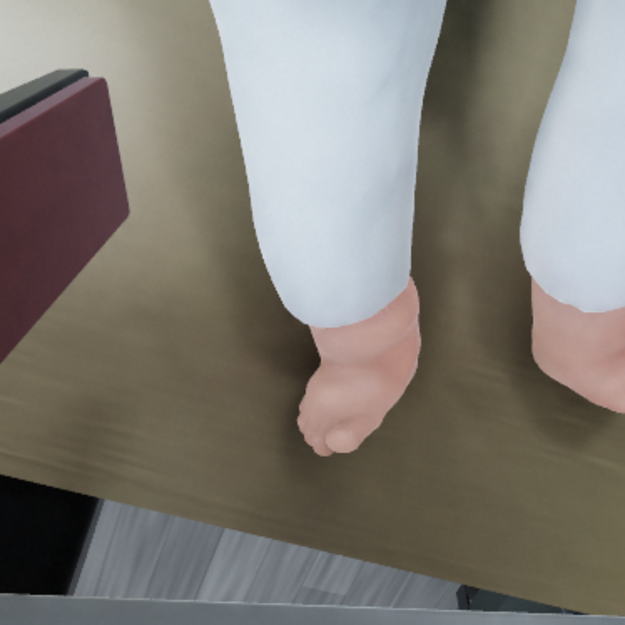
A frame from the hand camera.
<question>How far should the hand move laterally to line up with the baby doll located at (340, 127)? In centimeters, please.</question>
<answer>1.6 cm left</answer>
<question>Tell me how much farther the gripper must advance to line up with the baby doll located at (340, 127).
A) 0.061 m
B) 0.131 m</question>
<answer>A) 0.061 m</answer>
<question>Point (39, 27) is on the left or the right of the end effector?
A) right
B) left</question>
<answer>B) left</answer>
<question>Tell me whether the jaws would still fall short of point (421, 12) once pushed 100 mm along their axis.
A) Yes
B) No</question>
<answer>B) No</answer>
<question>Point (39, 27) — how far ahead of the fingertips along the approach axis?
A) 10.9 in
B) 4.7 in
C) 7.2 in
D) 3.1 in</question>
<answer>B) 4.7 in</answer>
